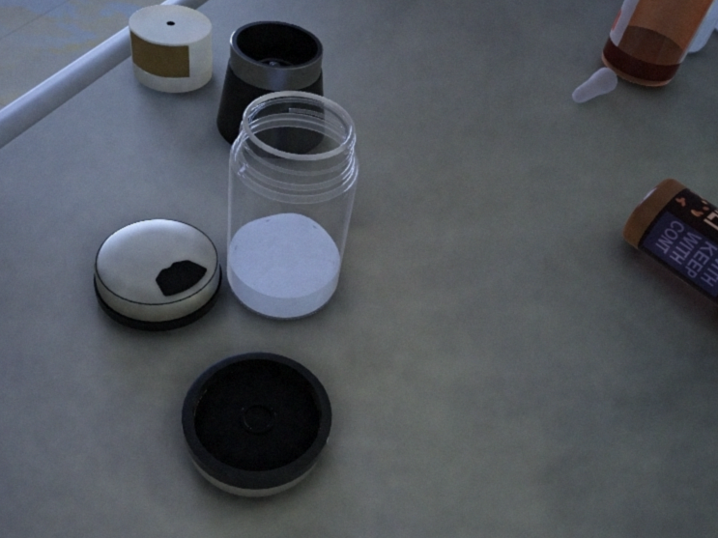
What is the depth value of the spice jar at x=702, y=227 (millimetres)?
345
closest to cam between the round jar lid at x=263, y=420 and the point at x=659, y=261?
round jar lid at x=263, y=420
farther from camera: the short white cylinder at x=169, y=57 or the point at x=572, y=533?
short white cylinder at x=169, y=57
I want to know how far the point at x=157, y=275 is from the camera. Use millimetres.
296
What's the length of the vector from the round jar lid at x=263, y=420 to the point at x=572, y=533 (millimetres)?
126
How far away from the viewer does the point at x=457, y=30 sit (millimetres)?
528
